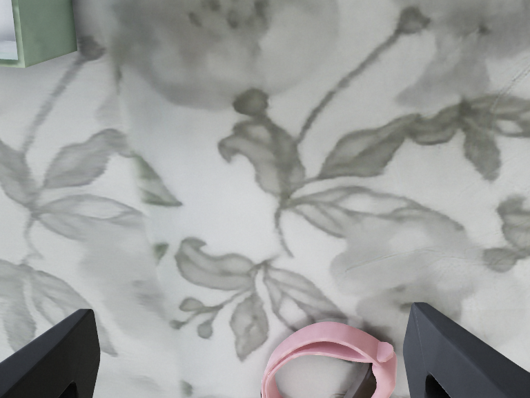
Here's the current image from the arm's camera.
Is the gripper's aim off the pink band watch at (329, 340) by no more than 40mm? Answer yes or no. No.
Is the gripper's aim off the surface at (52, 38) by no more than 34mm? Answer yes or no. No.
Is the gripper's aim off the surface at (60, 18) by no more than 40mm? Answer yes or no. No.
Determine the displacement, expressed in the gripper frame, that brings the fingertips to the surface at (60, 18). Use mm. Left: 67mm; up: 45mm; forward: 104mm.
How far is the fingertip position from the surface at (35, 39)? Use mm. 120mm.
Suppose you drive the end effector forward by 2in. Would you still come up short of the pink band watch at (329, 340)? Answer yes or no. Yes.
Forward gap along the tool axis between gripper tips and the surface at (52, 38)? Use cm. 9.7cm.
